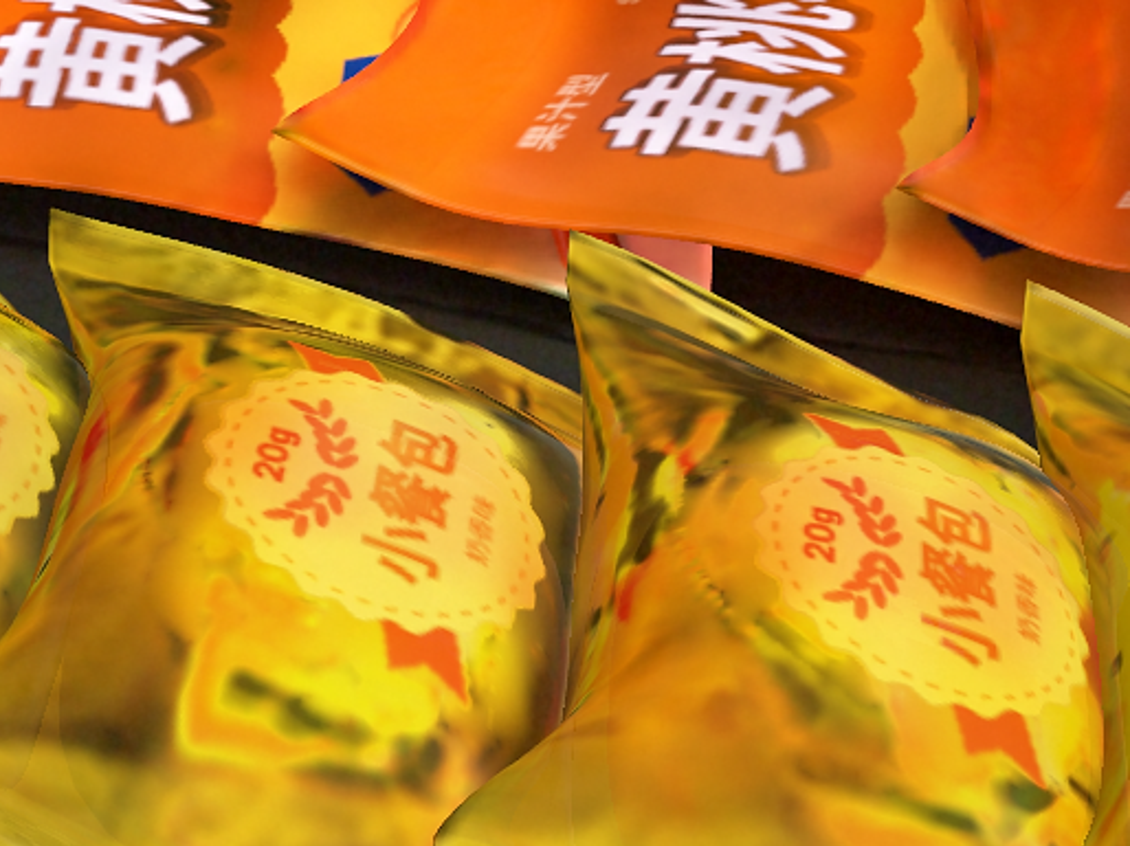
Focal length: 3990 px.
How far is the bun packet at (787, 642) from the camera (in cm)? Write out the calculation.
True span ≈ 5.7 cm
Opposite edges: (573, 580), (1103, 735)
Span in pixels = √((1103 − 573)² + (735 − 580)²) = 552 px
Depth = focal length × true span / span in pixels = 3990 × 5.7 / 552 = 41.2 cm
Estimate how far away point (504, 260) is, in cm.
51.2
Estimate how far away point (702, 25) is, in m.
0.531
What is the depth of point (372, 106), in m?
0.513
